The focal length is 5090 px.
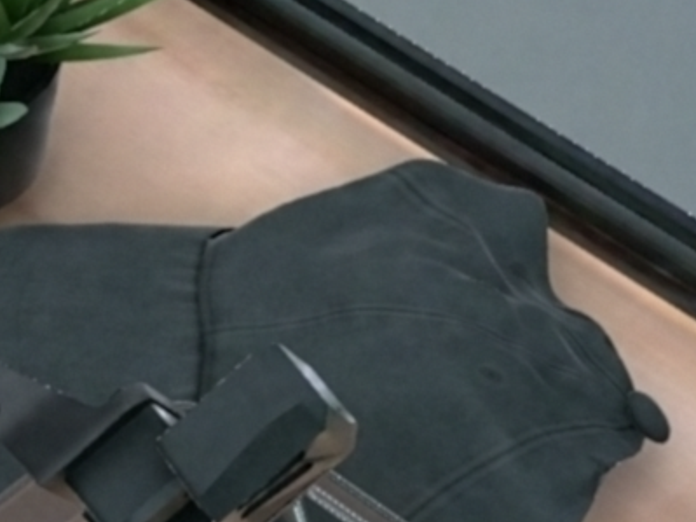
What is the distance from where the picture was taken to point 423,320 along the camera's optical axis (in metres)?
1.54

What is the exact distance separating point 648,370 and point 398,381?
12.3 cm

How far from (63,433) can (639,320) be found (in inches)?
24.46

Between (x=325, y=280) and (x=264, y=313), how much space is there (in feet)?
0.08

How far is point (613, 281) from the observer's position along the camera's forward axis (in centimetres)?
164.2

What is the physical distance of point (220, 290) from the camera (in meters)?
1.56

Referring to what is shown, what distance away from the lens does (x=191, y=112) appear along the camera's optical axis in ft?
5.50

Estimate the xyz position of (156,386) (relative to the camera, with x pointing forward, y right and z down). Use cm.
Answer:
(153.1, -5.8, 3.8)

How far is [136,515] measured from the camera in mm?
1025

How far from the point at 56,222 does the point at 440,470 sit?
0.18 metres

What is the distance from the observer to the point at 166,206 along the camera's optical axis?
5.392 feet

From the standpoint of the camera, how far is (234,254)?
1579 mm

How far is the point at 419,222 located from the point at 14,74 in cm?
13.7

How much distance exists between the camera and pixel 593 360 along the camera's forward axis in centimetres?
157.6

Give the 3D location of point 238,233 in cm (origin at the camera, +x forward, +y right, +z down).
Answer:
(158.9, -3.4, -0.9)

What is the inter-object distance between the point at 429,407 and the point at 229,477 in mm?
501

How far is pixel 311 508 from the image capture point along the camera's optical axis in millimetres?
1518

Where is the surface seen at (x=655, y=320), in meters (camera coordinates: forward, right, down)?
(1.631, 0.098, 0.019)
